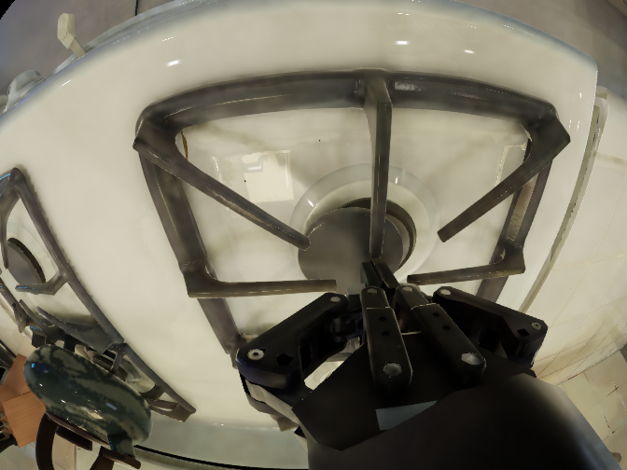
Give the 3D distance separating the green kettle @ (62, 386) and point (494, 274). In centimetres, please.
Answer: 43.9cm.
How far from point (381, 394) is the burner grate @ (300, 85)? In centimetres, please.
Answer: 12.8cm.
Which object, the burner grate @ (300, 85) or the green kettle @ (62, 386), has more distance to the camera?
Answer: The green kettle.
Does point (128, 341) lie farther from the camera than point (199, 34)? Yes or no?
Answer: Yes.
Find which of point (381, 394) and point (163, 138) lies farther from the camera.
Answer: Point (163, 138).
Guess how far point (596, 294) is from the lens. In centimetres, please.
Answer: 21.4cm.
